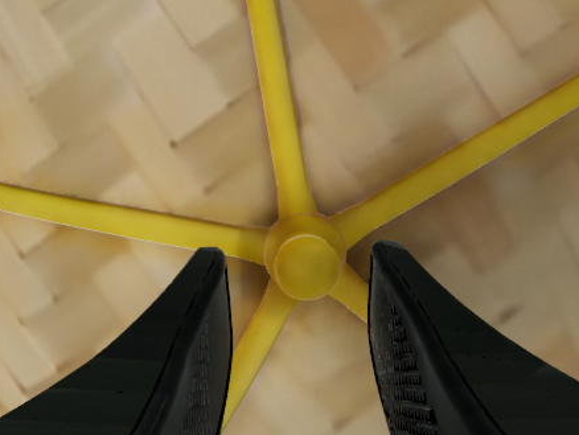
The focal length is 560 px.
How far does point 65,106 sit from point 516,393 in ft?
0.366

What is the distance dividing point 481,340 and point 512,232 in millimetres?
64

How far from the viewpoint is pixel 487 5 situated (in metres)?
0.125

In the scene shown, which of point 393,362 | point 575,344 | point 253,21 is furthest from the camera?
point 575,344

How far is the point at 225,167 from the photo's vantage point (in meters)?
0.126

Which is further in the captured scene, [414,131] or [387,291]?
[414,131]

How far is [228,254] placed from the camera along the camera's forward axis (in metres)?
0.129

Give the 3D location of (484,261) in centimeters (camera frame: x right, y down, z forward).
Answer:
(4.7, 1.0, 13.6)

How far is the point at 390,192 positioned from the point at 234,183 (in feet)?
0.115

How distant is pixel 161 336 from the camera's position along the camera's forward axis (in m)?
0.084

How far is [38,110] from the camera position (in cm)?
13.2

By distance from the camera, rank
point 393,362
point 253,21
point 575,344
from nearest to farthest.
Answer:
point 393,362 < point 253,21 < point 575,344

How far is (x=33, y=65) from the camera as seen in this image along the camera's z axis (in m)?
0.130

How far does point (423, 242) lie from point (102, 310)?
0.080 metres

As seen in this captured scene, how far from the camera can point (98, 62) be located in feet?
0.417

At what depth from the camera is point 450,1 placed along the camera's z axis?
0.404ft

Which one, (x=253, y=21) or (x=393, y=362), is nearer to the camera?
(x=393, y=362)

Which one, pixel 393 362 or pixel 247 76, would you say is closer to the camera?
pixel 393 362

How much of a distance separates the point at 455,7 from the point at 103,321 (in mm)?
113

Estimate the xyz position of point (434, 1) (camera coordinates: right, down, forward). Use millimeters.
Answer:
(33, -49, 123)

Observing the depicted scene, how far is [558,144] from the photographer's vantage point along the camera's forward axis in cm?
13.2

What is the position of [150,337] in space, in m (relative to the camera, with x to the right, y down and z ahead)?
(-0.020, 0.017, 0.084)

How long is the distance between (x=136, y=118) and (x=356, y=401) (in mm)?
89
